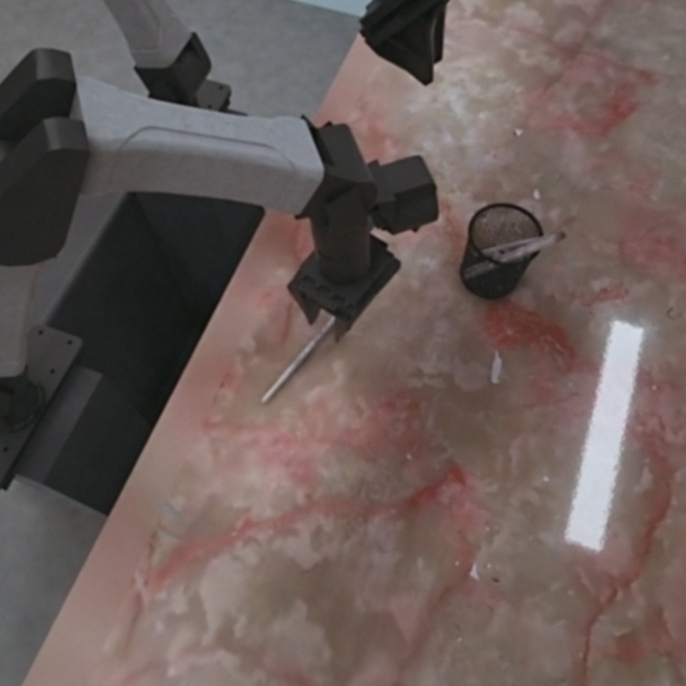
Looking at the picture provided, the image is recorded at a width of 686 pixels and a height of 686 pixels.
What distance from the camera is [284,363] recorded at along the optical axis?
0.77 meters

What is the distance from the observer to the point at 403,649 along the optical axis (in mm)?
642

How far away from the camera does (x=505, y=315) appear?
798 millimetres

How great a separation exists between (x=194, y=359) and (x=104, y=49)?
1687 mm

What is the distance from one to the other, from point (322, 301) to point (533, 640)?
0.41m

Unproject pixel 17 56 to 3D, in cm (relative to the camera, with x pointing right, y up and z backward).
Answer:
(-104.5, 92.1, -200.2)

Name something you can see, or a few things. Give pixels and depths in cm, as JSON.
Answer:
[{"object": "black mesh holder", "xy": [487, 289], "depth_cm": 78.4}]

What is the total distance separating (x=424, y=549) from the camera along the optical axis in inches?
26.84

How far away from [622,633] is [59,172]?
2.177ft

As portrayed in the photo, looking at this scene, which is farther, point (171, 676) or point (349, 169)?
point (171, 676)

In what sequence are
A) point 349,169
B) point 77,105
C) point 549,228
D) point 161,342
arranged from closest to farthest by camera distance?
point 77,105
point 349,169
point 549,228
point 161,342

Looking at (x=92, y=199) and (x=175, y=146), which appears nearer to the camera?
(x=175, y=146)

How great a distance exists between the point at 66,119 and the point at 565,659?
0.65 m

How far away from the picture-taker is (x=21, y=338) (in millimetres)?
575

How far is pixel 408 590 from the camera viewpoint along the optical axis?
2.183 ft

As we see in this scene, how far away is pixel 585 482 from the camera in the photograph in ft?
2.34

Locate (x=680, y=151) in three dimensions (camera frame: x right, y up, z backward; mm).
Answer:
(488, 277, -909)

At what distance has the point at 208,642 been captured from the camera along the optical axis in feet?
2.11
